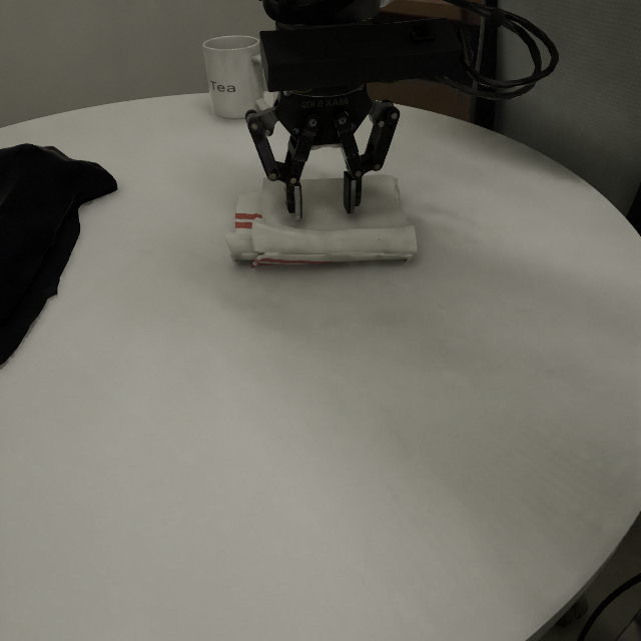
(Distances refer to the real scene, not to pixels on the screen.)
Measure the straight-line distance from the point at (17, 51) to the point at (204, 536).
about 105.1 cm
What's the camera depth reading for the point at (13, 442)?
about 35.6 cm
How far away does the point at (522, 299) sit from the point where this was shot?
about 45.9 cm
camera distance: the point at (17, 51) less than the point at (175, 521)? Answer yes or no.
no
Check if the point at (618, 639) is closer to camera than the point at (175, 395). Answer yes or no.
no
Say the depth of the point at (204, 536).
about 30.3 cm
